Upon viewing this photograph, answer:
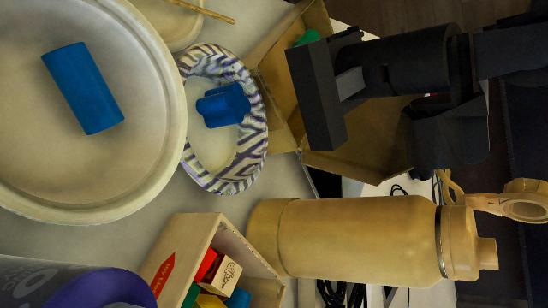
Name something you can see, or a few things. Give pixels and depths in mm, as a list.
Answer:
- blue block [62,66]: 233 mm
- tan water bottle [390,223]: 330 mm

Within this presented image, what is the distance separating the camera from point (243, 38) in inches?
18.09

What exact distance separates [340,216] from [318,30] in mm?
370

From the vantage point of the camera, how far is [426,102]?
31.6cm

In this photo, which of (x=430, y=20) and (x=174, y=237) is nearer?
(x=174, y=237)

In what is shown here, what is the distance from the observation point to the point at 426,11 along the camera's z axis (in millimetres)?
1831

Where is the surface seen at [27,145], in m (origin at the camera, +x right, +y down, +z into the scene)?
(-0.160, -0.006, 0.231)

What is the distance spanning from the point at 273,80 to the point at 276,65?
27mm

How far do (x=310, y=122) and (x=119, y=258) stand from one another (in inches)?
7.53

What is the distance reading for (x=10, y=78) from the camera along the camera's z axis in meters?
0.227

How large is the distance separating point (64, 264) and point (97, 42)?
0.588ft

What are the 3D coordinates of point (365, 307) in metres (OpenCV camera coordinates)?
(0.143, 0.241, 0.556)

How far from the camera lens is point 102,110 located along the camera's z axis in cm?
24.7

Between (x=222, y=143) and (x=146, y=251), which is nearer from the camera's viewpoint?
(x=146, y=251)

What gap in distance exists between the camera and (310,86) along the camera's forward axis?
0.288m

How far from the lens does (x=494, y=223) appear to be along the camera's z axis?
1.634 meters

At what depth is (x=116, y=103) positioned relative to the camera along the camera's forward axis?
10.18 inches

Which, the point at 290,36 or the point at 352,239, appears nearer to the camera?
the point at 352,239
